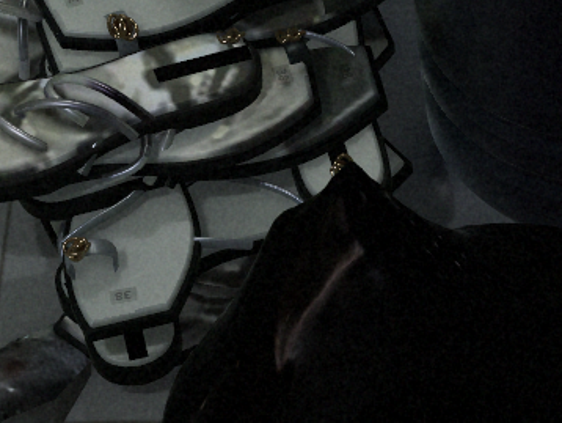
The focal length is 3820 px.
How much jaw opening does the heaped sandal at 148,272 require? In m, please. 0.09 m
Can you tell how far the heaped sandal at 148,272 is from the camera? In m, please. 2.51 m
